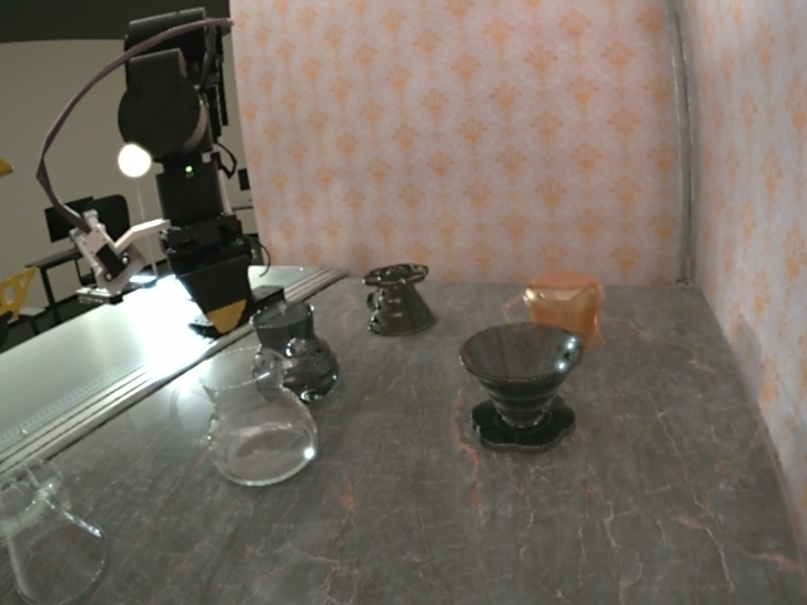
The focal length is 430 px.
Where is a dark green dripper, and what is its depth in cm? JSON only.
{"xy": [396, 281], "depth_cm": 60.9}
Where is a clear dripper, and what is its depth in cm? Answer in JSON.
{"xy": [64, 570], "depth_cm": 18.3}
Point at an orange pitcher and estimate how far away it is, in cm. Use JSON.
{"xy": [550, 302], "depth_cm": 47.4}
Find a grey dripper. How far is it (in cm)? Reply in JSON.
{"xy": [537, 364], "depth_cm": 39.1}
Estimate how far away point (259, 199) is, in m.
1.051
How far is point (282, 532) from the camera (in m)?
0.276
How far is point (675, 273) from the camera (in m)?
0.735
